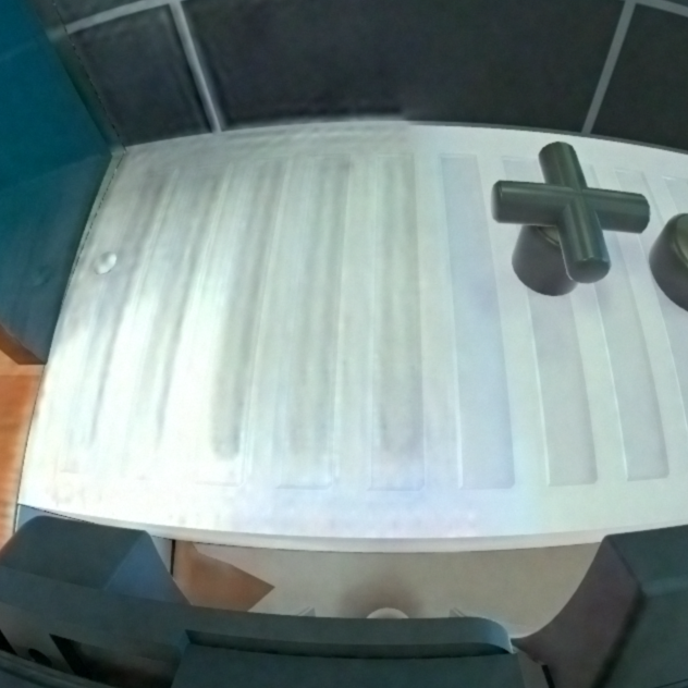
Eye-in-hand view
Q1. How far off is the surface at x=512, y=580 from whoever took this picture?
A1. Approximately 16cm

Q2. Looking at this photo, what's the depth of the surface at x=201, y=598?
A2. Approximately 16cm

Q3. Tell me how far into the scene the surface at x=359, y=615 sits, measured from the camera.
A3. Approximately 16cm

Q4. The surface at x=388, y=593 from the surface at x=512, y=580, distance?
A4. Approximately 5cm

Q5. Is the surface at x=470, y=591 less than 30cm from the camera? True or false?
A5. True

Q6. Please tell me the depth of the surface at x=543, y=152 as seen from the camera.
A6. Approximately 9cm

